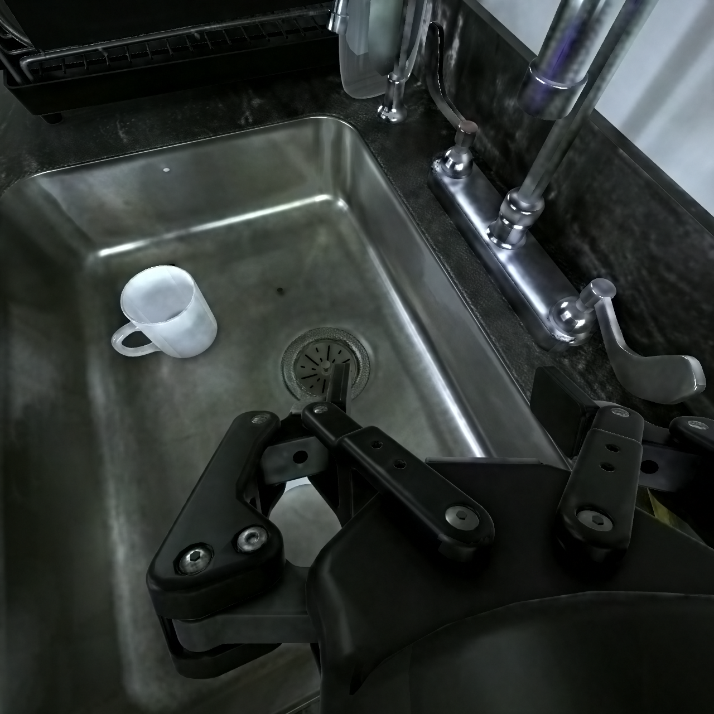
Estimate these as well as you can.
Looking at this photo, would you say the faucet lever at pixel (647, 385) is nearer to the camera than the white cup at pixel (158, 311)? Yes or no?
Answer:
Yes.
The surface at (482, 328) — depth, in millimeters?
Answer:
328 mm.
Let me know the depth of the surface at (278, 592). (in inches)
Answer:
2.7 in.
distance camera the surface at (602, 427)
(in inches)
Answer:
4.1 in.
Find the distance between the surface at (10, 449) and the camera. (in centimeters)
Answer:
27.5 cm.
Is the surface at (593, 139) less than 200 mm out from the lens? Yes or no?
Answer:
No.
